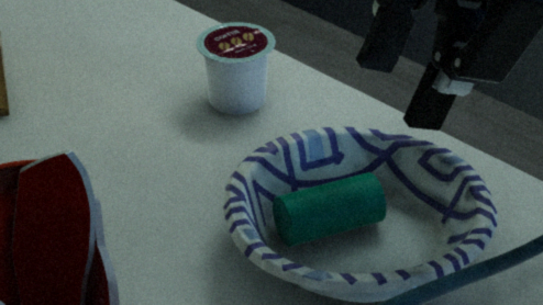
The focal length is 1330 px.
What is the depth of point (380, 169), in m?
0.798
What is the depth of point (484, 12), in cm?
68.7
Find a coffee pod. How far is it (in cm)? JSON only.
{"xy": [248, 53], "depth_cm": 85.5}
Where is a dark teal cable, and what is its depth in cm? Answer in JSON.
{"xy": [411, 295], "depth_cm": 57.2}
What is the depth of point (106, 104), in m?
0.880
